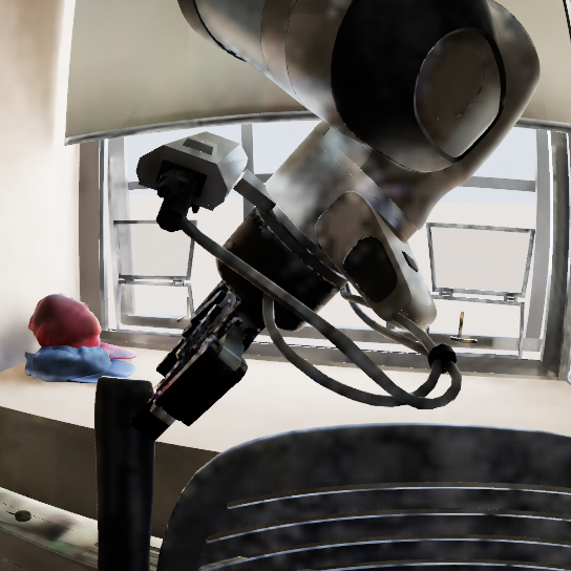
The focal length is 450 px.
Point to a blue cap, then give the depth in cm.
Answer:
(40,362), 81.5 cm

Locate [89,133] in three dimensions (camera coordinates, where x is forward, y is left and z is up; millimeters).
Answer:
(1015, 476, 386)

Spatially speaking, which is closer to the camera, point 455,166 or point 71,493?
point 455,166

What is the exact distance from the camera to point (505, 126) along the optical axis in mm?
227

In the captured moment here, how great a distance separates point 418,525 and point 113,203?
1216 millimetres

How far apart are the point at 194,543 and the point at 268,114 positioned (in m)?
0.833

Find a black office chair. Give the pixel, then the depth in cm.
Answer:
(322,455), 38.3 cm

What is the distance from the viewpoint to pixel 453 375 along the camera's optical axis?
173 mm

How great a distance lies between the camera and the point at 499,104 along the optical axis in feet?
0.600

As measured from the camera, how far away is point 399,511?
54.7 centimetres

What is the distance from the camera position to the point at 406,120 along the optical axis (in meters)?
0.160

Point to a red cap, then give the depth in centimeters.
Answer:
(80, 323), 88.9 centimeters

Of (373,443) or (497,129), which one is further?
(373,443)

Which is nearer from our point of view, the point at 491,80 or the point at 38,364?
the point at 491,80

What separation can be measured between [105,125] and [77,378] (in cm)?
61.2

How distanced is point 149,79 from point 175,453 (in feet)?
2.753

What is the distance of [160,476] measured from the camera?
611 millimetres

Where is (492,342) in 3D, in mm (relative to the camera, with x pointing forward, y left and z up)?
(1117, -552, -143)

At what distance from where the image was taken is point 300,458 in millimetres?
374

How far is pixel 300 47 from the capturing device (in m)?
0.157
